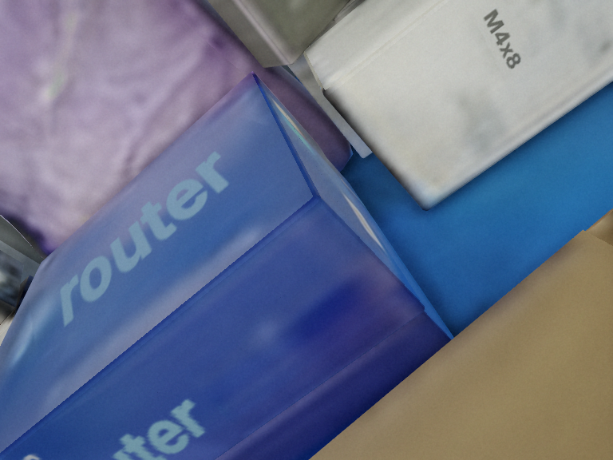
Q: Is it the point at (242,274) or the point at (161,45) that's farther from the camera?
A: The point at (161,45).
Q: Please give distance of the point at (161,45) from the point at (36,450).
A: 223 mm.
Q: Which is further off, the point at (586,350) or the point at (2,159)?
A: The point at (2,159).
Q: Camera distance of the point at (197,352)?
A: 144 mm.
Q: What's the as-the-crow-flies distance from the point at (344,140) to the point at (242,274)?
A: 214 mm.
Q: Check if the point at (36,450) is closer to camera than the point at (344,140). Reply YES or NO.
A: YES.
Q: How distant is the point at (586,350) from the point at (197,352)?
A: 108 mm.
